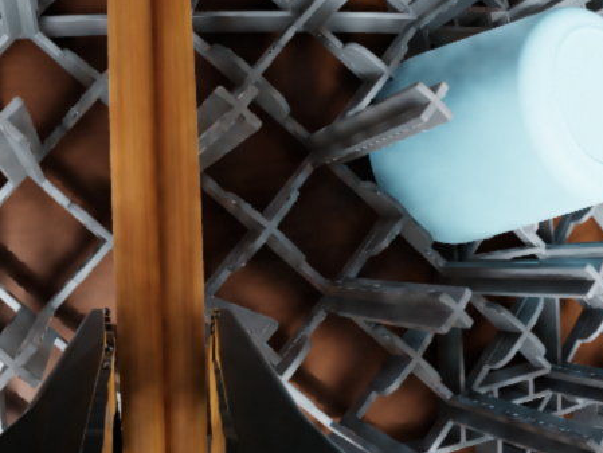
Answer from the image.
less depth (the wooden chopstick @ column 167, row 23 vs pixel column 15, row 378): the wooden chopstick @ column 167, row 23
depth reading for pixel column 416, row 6: 24.2 centimeters
pixel column 351, row 143 depth value: 19.6 centimeters
pixel column 340, row 405 z-depth: 24.7 centimeters
nearer item, pixel column 69, row 40 vs pixel column 399, row 410: pixel column 69, row 40
